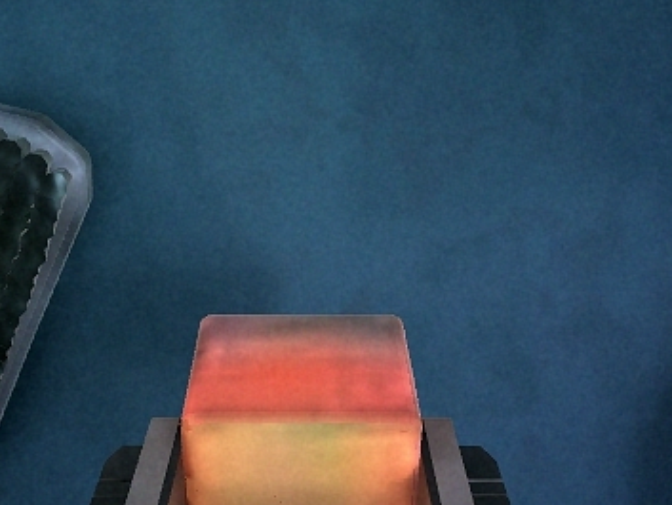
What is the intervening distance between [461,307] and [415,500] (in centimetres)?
11.6

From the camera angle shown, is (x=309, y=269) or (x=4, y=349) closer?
(x=4, y=349)

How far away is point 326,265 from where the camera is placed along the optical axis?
0.271m

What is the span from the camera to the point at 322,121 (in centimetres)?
25.7

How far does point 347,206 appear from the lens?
266 millimetres

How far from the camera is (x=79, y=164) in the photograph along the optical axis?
0.249 m

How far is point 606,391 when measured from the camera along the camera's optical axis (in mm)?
289

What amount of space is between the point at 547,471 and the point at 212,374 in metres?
0.157

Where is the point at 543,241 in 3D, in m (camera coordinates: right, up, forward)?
(0.056, 0.003, 0.272)

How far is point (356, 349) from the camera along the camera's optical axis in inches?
7.18

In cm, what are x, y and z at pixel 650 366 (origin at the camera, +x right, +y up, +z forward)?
(9.0, -3.3, 28.7)

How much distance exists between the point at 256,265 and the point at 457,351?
62 millimetres

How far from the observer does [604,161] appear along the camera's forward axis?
26.4cm

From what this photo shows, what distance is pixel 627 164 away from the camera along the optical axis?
0.869 ft

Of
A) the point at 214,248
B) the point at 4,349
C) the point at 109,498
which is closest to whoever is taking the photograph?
the point at 109,498

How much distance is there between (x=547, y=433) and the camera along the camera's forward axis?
0.961 feet

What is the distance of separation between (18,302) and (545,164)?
0.139 meters

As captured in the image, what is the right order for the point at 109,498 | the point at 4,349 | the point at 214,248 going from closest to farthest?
1. the point at 109,498
2. the point at 4,349
3. the point at 214,248

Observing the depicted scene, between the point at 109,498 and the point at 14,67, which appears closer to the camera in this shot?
the point at 109,498

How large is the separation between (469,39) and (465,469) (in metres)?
0.123

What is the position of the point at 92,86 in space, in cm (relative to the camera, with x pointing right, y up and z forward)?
(-6.2, 4.2, 25.2)

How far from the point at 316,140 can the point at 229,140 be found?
23 mm
